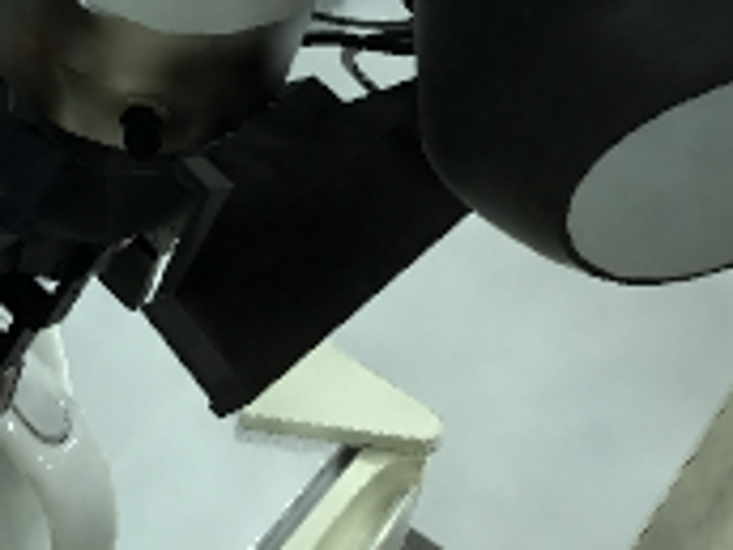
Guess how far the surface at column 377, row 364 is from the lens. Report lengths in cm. 106.6
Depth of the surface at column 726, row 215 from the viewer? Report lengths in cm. 30.3
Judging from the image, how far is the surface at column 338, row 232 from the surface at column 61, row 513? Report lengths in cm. 24.5
